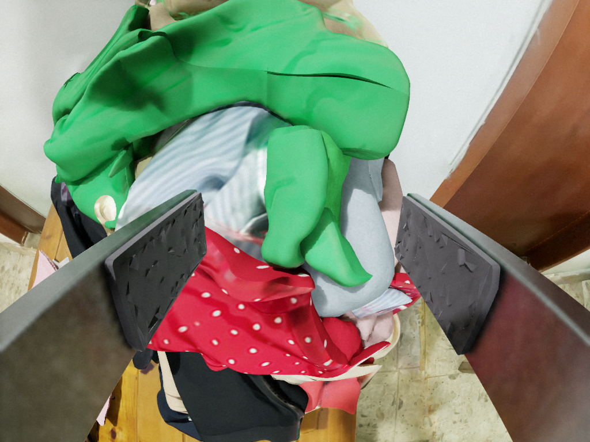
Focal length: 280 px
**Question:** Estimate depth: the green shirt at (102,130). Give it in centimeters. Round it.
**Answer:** approx. 15 cm

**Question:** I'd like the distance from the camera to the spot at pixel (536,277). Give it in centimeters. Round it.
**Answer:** approx. 3 cm

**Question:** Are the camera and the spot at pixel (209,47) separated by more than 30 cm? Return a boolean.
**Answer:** false

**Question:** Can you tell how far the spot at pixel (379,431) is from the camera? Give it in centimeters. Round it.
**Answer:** approx. 97 cm

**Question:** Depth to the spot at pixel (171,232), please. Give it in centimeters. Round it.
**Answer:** approx. 7 cm

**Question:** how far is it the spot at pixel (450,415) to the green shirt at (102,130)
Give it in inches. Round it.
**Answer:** approx. 61 in

